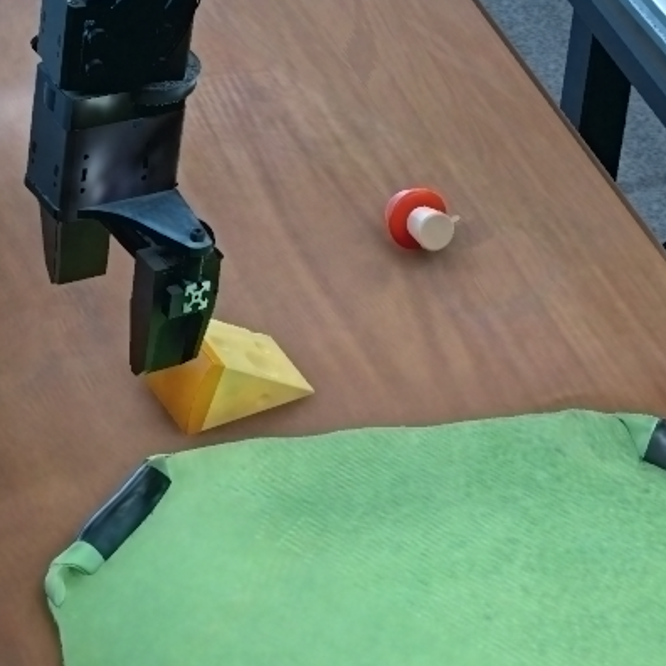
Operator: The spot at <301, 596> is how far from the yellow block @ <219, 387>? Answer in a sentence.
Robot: The real-world distance between the yellow block @ <219, 387> and the spot at <301, 596> is approximately 3.8 inches.
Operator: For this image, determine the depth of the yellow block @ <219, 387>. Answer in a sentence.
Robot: The estimated depth of the yellow block @ <219, 387> from the camera is 39.3 inches.
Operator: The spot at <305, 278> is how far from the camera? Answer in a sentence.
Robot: The spot at <305, 278> has a depth from the camera of 42.6 inches.
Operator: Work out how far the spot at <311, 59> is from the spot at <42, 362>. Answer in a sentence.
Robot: Going straight from the spot at <311, 59> to the spot at <42, 362> covers 9.3 inches.
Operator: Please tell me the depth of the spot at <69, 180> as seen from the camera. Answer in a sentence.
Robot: In this image, the depth of the spot at <69, 180> is roughly 34.9 inches.
